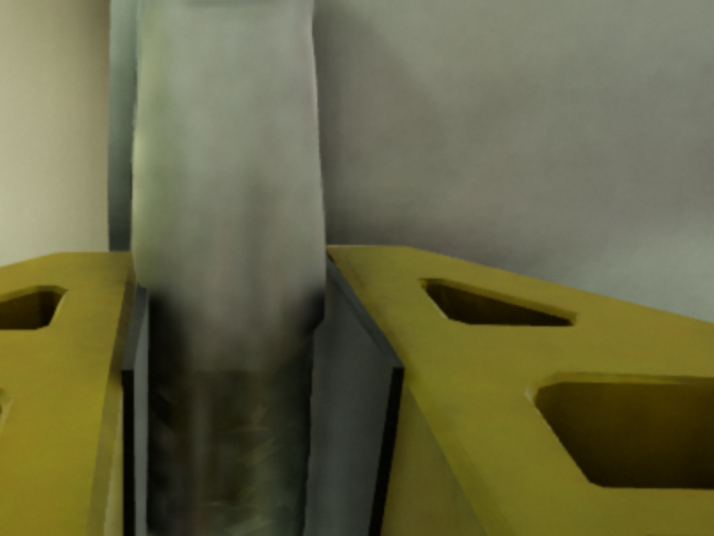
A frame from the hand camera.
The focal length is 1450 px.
| pixel (231, 325) distance from viewpoint | 2.6 inches |
| front-most of pixel (348, 406), pixel (612, 184) | pixel (348, 406) |
| pixel (224, 268) camera range | 2.6 inches |
| estimated depth of pixel (189, 85) | 2.6 inches |
| camera range to pixel (233, 214) | 2.5 inches |
| pixel (457, 415) camera range | 2.1 inches |
